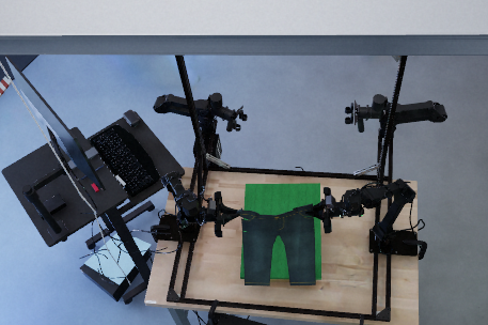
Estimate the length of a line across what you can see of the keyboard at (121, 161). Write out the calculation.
True size ≈ 19.7 cm
Edge pixels: (111, 169), (141, 147)
Size in pixels = √((141 - 111)² + (169 - 147)²) = 37 px
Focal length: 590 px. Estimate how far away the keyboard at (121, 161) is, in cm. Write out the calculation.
Depth = focal length × true size / size in pixels = 590 × 19.7 / 37 = 314.1 cm
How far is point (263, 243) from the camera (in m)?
2.48
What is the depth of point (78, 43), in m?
0.86
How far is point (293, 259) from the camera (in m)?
2.56
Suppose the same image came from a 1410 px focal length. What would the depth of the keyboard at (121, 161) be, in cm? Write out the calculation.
Depth = focal length × true size / size in pixels = 1410 × 19.7 / 37 = 750.7 cm
